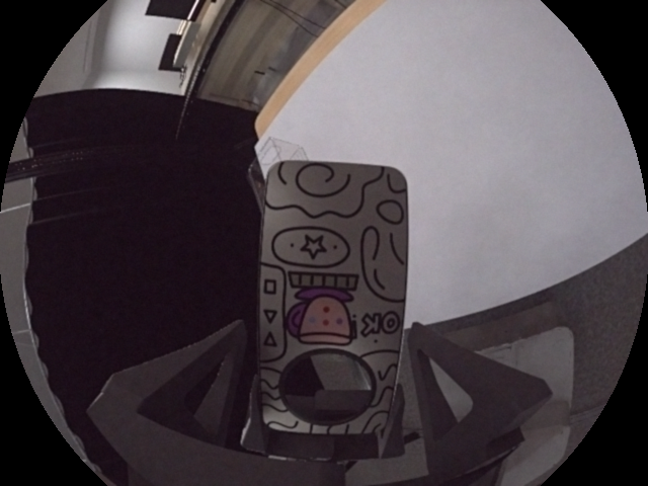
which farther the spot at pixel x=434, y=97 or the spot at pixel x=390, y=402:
The spot at pixel x=434, y=97.
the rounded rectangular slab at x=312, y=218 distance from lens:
11 cm.
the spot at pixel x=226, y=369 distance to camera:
9 cm.
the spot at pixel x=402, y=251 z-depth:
11 cm.
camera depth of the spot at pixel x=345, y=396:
16 cm.
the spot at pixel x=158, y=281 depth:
98 cm.
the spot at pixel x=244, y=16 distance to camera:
77 cm.
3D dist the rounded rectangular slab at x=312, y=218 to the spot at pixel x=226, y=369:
9 cm.
